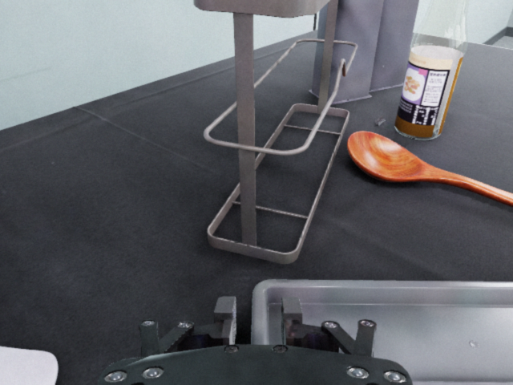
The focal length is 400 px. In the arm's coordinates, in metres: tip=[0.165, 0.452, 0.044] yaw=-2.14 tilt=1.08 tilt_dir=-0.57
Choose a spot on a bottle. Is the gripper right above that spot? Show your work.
Bottle: pixel (433, 45)
Going straight down, the gripper lands at: (258, 343)
Error right in the picture ≈ 0.149 m
Error up in the picture ≈ 0.242 m
Picture right, in the arm's axes = (cos(yaw), sin(yaw)) = (cos(-2.14), sin(-2.14)) = (-0.539, -0.842)
Picture up, in the arm's axes = (-sin(yaw), cos(yaw)) = (0.842, -0.539)
Move = error right · picture right + error up · picture up = 0.149 · (-0.539, -0.842) + 0.242 · (0.842, -0.539) = (0.123, -0.256) m
Goal = tip + move = (0.165, 0.452) + (0.123, -0.256) = (0.288, 0.196) m
Distance to move = √(0.123² + (-0.256)²) = 0.284 m
Lined up (within 0.02 m)? 0.284 ≥ 0.02, so no
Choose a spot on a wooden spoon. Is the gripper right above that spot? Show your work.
Wooden spoon: pixel (383, 151)
Going straight down, the gripper lands at: (258, 343)
Error right in the picture ≈ 0.112 m
Error up in the picture ≈ 0.202 m
Picture right, in the arm's axes = (cos(yaw), sin(yaw)) = (cos(-2.14), sin(-2.14)) = (-0.539, -0.842)
Picture up, in the arm's axes = (-sin(yaw), cos(yaw)) = (0.842, -0.539)
Move = error right · picture right + error up · picture up = 0.112 · (-0.539, -0.842) + 0.202 · (0.842, -0.539) = (0.110, -0.203) m
Goal = tip + move = (0.165, 0.452) + (0.110, -0.203) = (0.275, 0.249) m
Distance to move = √(0.110² + (-0.203)²) = 0.231 m
Lined up (within 0.02 m)? 0.231 ≥ 0.02, so no
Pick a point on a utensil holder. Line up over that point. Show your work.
Utensil holder: pixel (242, 82)
Going straight down, the gripper lands at: (258, 343)
Error right in the picture ≈ -0.009 m
Error up in the picture ≈ 0.077 m
Picture right, in the arm's axes = (cos(yaw), sin(yaw)) = (cos(-2.14), sin(-2.14)) = (-0.539, -0.842)
Picture up, in the arm's axes = (-sin(yaw), cos(yaw)) = (0.842, -0.539)
Move = error right · picture right + error up · picture up = -0.009 · (-0.539, -0.842) + 0.077 · (0.842, -0.539) = (0.070, -0.034) m
Goal = tip + move = (0.165, 0.452) + (0.070, -0.034) = (0.235, 0.418) m
Distance to move = √(0.070² + (-0.034)²) = 0.078 m
Already lined up (within 0.02 m)? 0.078 ≥ 0.02, so no
